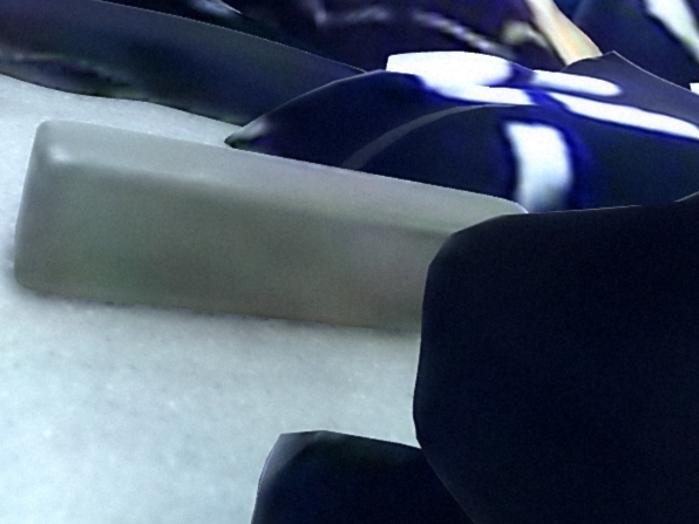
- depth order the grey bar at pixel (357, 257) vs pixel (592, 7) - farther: pixel (592, 7)
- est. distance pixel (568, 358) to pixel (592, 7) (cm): 95
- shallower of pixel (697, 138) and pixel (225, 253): pixel (225, 253)
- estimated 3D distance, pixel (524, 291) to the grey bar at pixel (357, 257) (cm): 27
